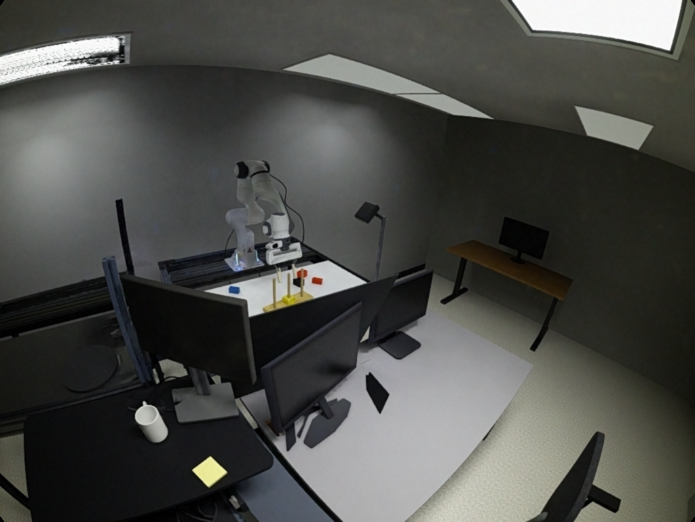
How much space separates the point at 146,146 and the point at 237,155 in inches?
29.04

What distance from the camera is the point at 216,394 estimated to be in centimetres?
91.1

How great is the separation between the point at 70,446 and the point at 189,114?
6.907 feet

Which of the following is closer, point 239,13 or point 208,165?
point 239,13

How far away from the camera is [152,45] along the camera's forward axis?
107.1 cm

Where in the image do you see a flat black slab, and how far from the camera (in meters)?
(376,397), 1.291 meters

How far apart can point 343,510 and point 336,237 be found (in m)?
2.65

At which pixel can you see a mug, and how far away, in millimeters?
(148,413), 713 millimeters

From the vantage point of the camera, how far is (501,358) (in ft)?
5.17

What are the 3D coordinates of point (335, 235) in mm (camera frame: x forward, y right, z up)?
(3151, -126, 271)

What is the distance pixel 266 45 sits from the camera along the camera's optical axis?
137.8 centimetres

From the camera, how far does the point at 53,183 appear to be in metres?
1.25

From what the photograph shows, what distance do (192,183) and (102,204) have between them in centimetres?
71.8

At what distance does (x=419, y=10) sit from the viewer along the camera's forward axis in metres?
0.83

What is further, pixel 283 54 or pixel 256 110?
pixel 256 110

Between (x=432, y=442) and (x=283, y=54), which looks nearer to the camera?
(x=432, y=442)

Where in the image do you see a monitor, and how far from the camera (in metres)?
[337, 347], 1.118 metres

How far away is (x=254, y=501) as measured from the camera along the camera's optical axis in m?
0.75

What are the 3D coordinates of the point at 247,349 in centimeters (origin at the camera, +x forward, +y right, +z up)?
(72.4, -26.2, -23.0)

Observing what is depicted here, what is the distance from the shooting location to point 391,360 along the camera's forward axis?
1.55 m
